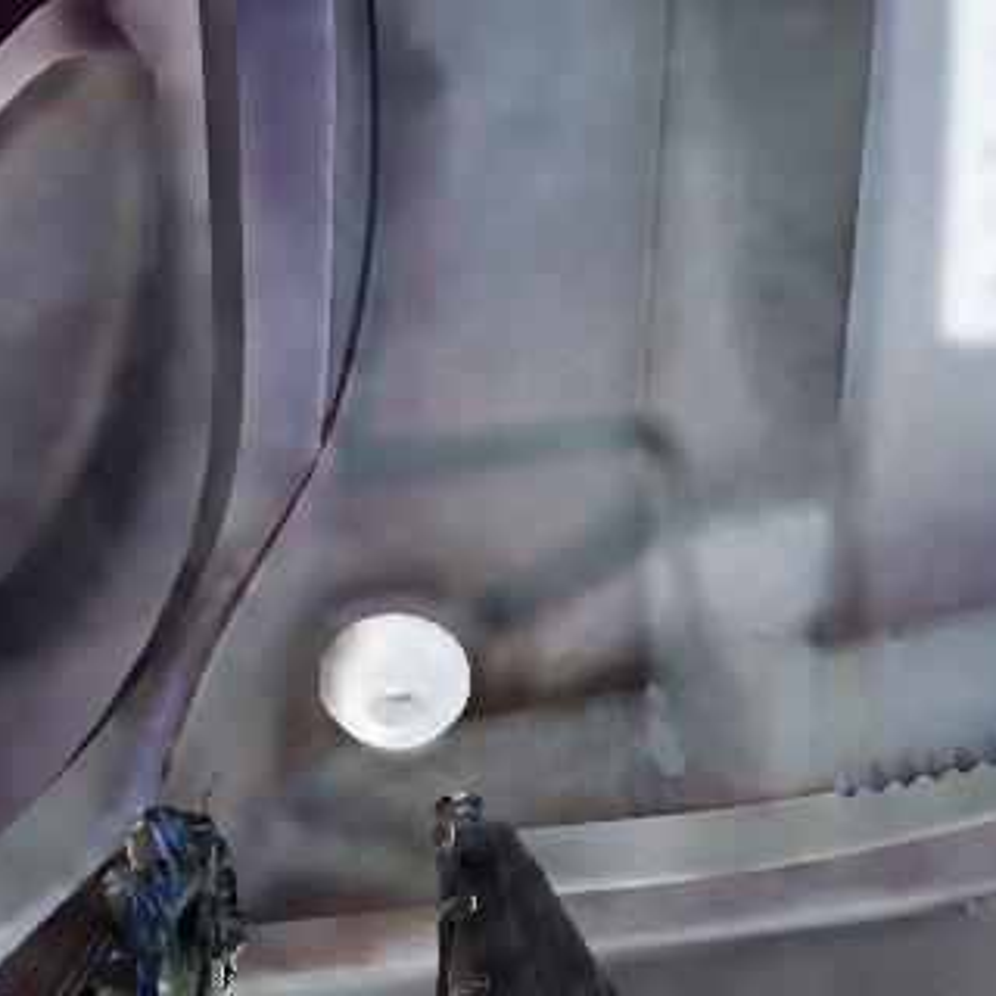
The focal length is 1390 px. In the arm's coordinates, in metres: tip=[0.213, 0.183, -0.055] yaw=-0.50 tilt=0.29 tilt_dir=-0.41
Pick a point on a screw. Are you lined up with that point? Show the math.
Screw: pixel (403, 689)
Going straight down, the gripper lands at: (279, 725)
Error right in the picture ≈ 0.008 m
Error up in the picture ≈ 0.003 m
Picture right, in the arm's axes = (cos(yaw), sin(yaw)) = (cos(-0.50), sin(-0.50)) = (0.878, -0.479)
Picture up, in the arm's axes = (-sin(yaw), cos(yaw)) = (0.479, 0.878)
Move = error right * picture right + error up * picture up = 0.008 * (0.878, -0.479) + 0.003 * (0.479, 0.878) = (0.008, -0.001) m
Target = tip + move = (0.213, 0.183) + (0.008, -0.001) = (0.221, 0.182) m
Length of the move = sqrt(0.008^2 + (-0.001)^2) = 0.008 m
Lined up (within 0.02 m)? 0.008 < 0.02, so yes
